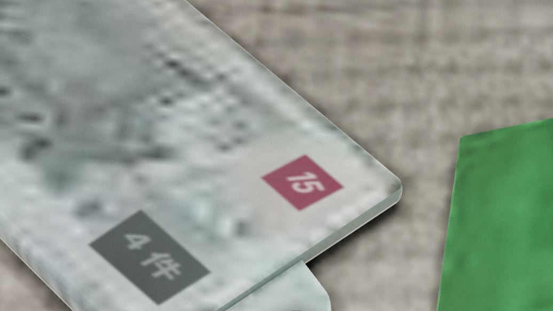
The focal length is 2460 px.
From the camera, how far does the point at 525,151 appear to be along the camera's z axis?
0.557 m

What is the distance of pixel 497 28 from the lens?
0.605 meters

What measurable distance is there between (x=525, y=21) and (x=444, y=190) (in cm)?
6.2

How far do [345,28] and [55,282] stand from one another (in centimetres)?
11.1

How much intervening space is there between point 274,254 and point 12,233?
58 millimetres

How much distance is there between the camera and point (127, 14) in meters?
0.591

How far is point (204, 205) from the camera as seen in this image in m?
0.550

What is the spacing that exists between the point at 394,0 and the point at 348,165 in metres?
0.065

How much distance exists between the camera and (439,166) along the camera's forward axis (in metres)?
0.572

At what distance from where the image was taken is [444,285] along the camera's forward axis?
53.8cm

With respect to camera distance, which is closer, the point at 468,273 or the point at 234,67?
the point at 468,273

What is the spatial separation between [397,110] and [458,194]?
3.6 cm

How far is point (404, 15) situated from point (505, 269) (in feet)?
0.315

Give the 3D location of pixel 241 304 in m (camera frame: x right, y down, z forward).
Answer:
(-0.008, 0.032, 0.535)

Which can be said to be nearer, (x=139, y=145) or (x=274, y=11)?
(x=139, y=145)

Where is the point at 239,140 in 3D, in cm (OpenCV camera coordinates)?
(-0.8, -0.4, 56.4)

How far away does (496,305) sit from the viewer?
0.527 m

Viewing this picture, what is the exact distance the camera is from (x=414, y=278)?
0.549 m

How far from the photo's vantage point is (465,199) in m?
0.554

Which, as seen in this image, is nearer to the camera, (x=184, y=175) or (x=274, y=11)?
(x=184, y=175)

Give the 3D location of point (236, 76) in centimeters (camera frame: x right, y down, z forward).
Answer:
(-1.0, -1.9, 57.9)
